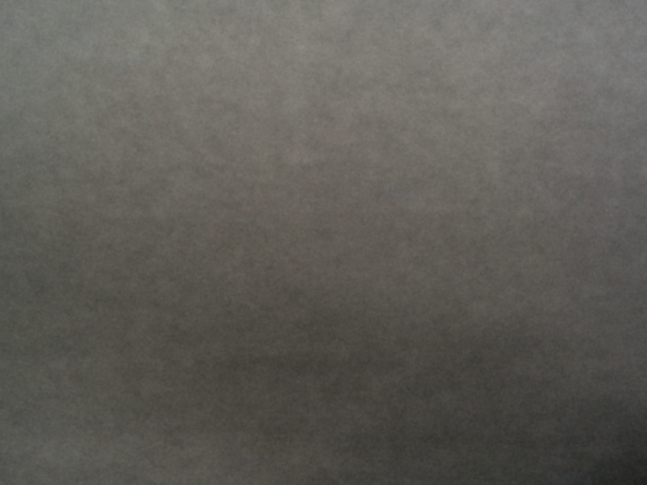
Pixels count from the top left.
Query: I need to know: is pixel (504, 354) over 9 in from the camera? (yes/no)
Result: no
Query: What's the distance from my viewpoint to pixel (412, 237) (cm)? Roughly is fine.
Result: approx. 10 cm
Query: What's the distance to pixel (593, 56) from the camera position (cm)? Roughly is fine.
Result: approx. 9 cm
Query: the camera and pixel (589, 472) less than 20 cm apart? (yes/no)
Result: yes
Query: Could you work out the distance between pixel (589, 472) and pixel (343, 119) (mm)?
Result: approx. 57 mm
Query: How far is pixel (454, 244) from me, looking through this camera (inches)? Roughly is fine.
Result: approx. 4 in
